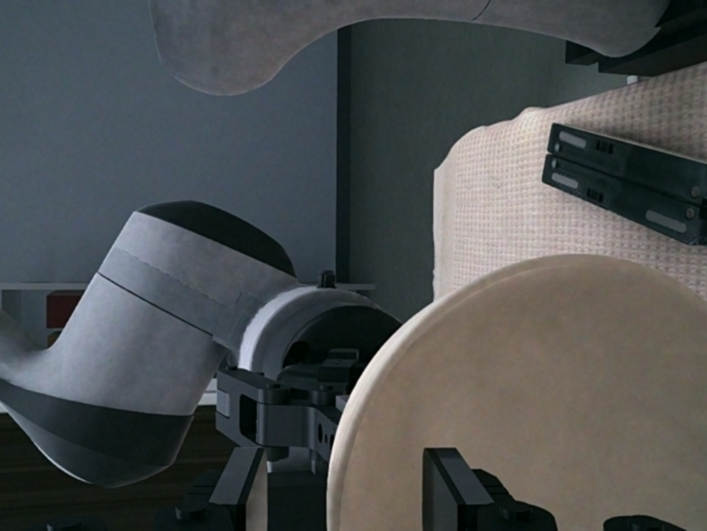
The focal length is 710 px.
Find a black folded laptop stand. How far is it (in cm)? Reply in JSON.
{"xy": [651, 185], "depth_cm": 55.9}
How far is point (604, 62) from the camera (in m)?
0.650
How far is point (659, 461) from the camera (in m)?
0.201
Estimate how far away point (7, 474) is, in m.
1.188
